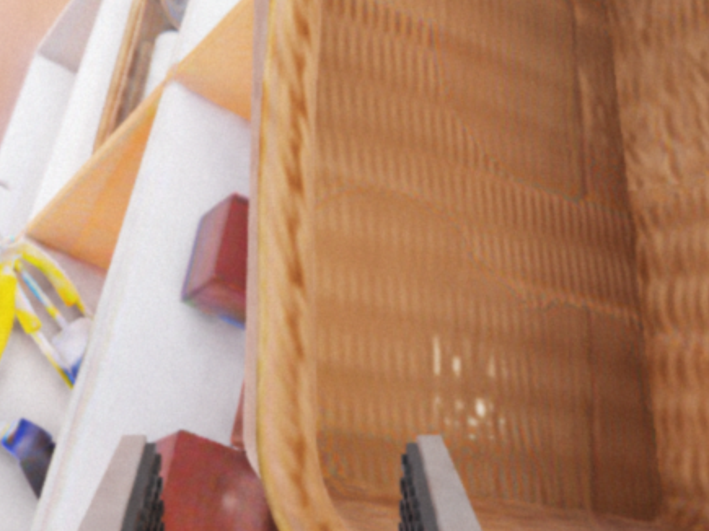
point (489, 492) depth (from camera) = 34.3 centimeters
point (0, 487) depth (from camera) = 84.9 centimeters
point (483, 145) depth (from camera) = 39.5 centimeters
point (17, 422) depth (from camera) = 84.7 centimeters
